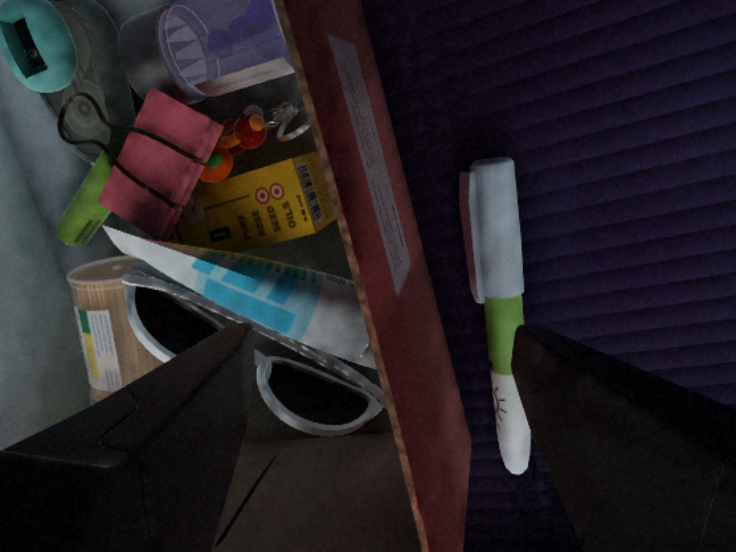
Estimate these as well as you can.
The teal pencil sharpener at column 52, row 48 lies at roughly 0.210m from the camera.
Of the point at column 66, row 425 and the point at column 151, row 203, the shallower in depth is the point at column 66, row 425.
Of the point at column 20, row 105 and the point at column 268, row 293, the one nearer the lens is the point at column 268, row 293.
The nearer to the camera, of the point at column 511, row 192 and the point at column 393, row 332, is the point at column 393, row 332.
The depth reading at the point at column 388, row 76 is 0.216m.
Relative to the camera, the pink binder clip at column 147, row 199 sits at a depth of 0.200m.
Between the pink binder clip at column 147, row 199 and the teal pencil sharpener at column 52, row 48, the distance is 0.079m.
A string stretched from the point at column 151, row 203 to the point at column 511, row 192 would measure 0.136m.
